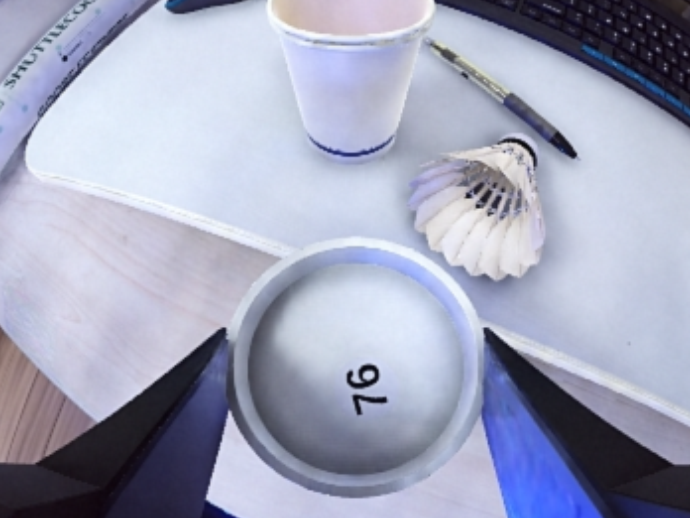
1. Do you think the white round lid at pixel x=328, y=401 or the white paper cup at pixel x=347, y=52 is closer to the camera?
the white round lid
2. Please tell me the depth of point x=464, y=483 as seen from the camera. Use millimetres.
about 187 mm
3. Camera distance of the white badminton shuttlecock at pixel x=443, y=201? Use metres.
about 0.180 m
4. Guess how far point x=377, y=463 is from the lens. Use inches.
about 3.4 in
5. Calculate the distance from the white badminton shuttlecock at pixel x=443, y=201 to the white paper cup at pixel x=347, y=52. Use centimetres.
about 8.8 cm
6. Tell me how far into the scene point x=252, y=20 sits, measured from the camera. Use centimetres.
about 26.6 cm
